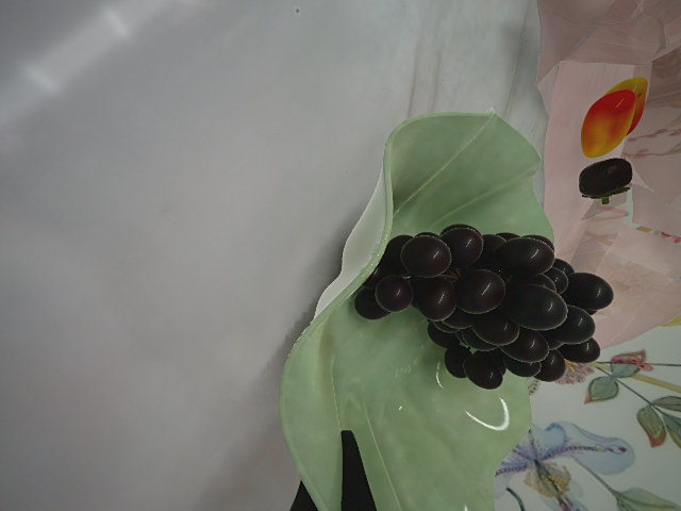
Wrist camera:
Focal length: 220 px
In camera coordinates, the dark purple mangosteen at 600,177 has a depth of 327 millimeters.
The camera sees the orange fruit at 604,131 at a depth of 296 millimeters.
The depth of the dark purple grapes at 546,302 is 80 millimeters.
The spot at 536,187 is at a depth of 285 millimeters.
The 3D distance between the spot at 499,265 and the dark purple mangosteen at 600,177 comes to 405 millimeters.
